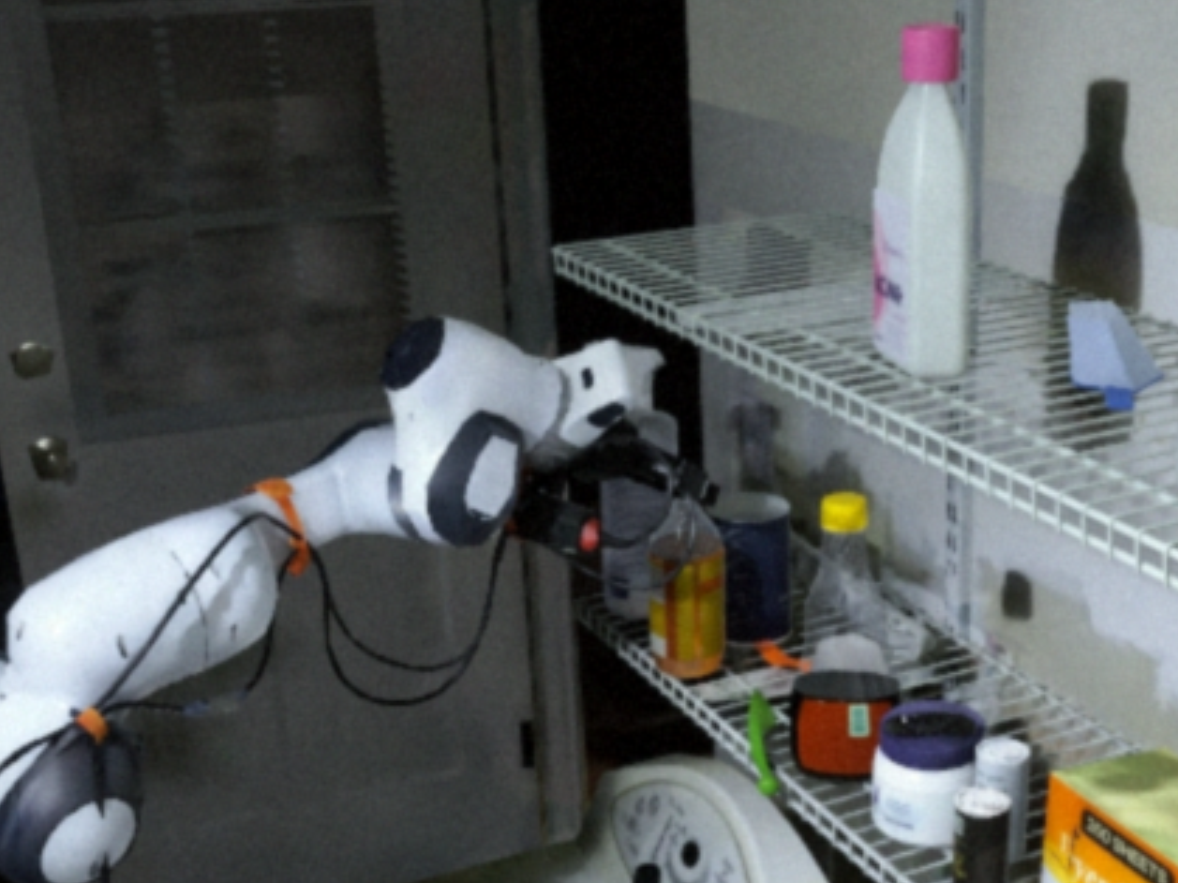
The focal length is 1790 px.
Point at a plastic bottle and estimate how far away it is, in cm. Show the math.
Position in the image: (850, 670)
Endpoints: (840, 781), (857, 531)
Size in the image = √((857 - 840)² + (781 - 531)²) = 251 px
Physical size ≈ 21.9 cm
Distance = focal length × physical size / size in the image = 1790 × 21.9 / 251 = 156.2 cm
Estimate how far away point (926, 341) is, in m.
1.327
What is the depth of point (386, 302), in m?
2.834
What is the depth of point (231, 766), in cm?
302.4
